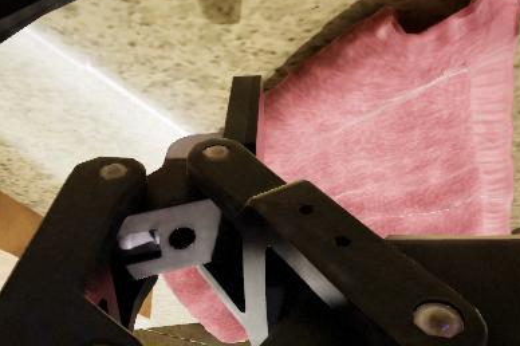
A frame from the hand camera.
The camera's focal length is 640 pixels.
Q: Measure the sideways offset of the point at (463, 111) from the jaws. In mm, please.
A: 29 mm to the right.
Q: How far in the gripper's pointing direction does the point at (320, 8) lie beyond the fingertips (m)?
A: 0.012 m.
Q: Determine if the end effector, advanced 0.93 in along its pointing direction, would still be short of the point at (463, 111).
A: Yes.
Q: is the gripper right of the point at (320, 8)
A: Yes.
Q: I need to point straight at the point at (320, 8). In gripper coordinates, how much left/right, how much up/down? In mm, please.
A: 22 mm to the left / 20 mm up.
